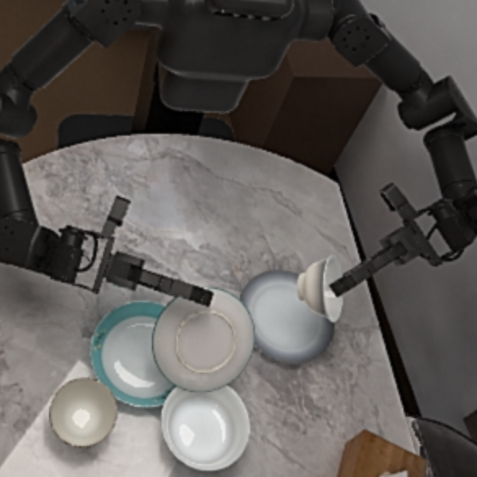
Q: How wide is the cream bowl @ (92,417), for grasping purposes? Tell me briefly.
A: To fit around the cream bowl @ (92,417), the fingers should spread 12 cm.
